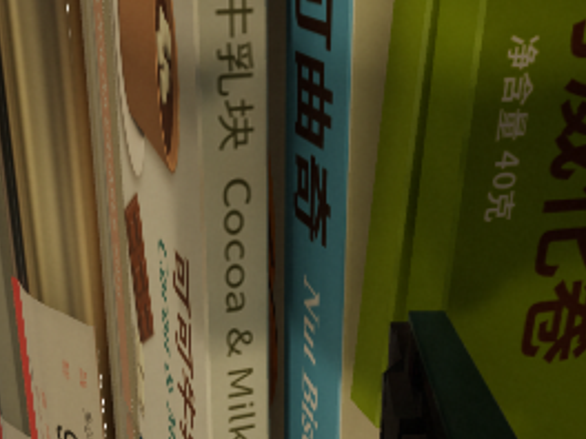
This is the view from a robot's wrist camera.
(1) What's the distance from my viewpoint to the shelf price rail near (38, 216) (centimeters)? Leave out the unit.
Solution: 24.1
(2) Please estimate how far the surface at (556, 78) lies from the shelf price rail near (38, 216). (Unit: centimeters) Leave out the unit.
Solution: 15.2
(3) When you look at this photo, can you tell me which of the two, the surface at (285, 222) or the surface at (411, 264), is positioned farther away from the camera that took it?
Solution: surface at (285, 222)
